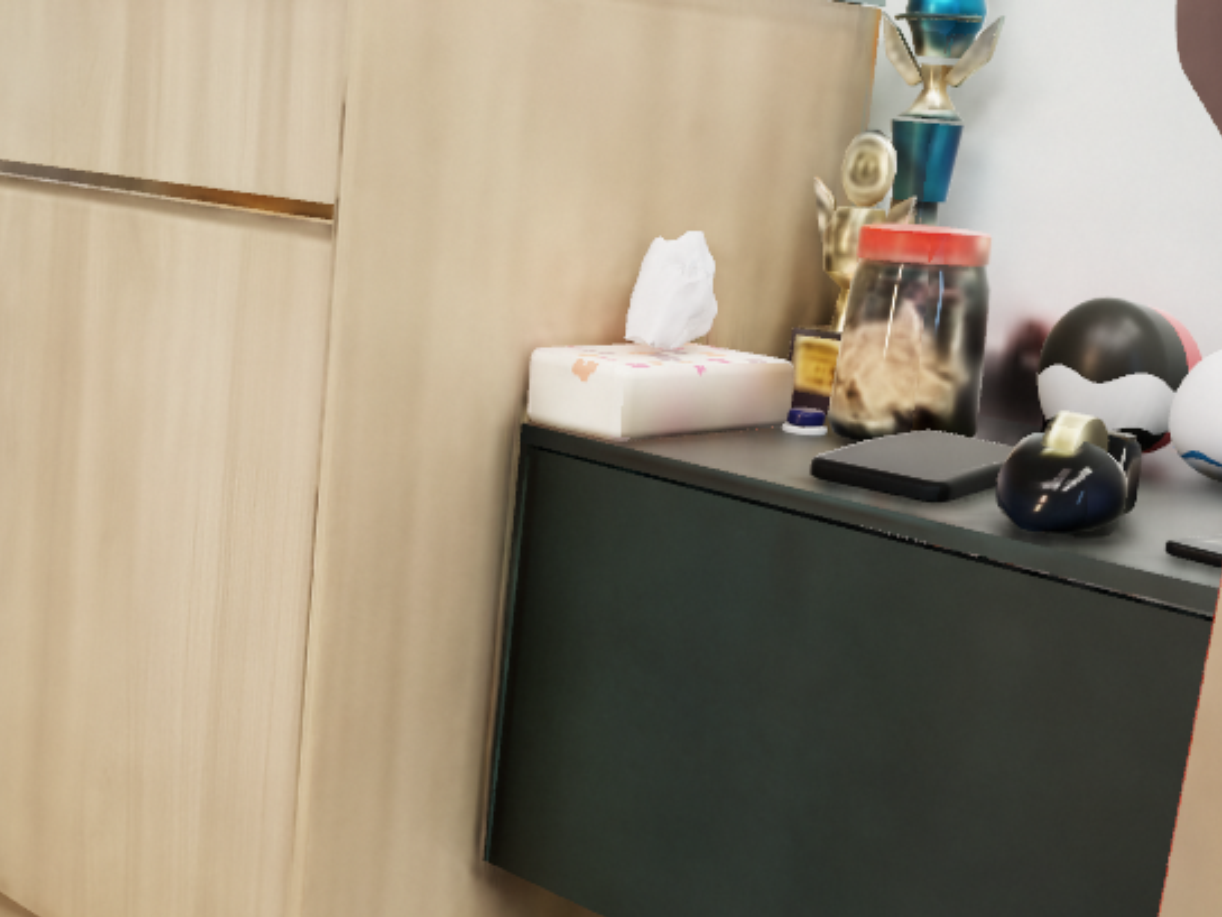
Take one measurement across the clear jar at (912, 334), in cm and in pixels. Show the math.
Actual span ≈ 10.6 cm
Edge pixels: (843, 327), (986, 342)
Span in pixels = √((986 − 843)² + (342 − 327)²) = 144 px
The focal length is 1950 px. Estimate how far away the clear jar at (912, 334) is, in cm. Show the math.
Distance from the camera = focal length × actual span / span in pixels = 1950 × 10.6 / 144 = 143.5 cm
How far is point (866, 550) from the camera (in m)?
1.237
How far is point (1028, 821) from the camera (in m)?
1.166
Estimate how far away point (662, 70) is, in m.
1.489
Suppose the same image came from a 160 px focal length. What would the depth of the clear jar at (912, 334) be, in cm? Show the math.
Distance from the camera = focal length × actual span / span in pixels = 160 × 10.6 / 144 = 11.8 cm
